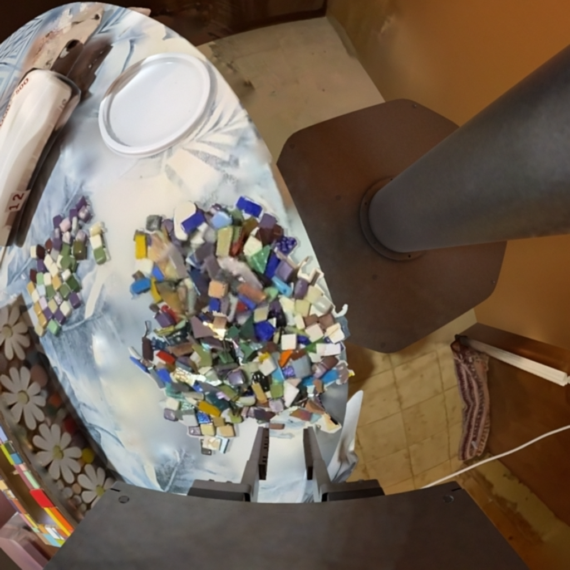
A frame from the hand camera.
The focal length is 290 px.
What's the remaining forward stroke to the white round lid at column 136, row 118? Roughly 2.1 in.
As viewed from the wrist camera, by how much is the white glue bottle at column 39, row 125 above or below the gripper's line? Up: 10.1 in.
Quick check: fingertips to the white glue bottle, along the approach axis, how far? Roughly 0.5 in.
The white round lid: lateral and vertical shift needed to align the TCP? Left: 5.6 in and up: 10.2 in.
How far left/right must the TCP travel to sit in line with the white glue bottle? Left: 9.4 in.
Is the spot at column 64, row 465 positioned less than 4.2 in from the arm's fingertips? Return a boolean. False
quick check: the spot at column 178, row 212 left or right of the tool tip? Left.
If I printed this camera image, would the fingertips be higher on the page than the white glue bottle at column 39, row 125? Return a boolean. False.
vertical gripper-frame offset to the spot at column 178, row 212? Up: 6.2 in.
